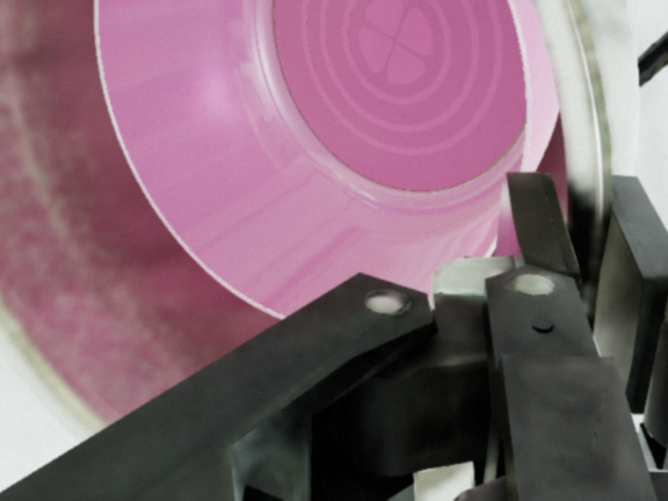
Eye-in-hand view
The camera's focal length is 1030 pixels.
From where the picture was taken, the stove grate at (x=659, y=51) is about 25.6 centimetres away.
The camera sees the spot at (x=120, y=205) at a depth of 28.5 centimetres.
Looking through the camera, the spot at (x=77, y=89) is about 27.8 centimetres away.
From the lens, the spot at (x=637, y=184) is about 16.0 centimetres away.
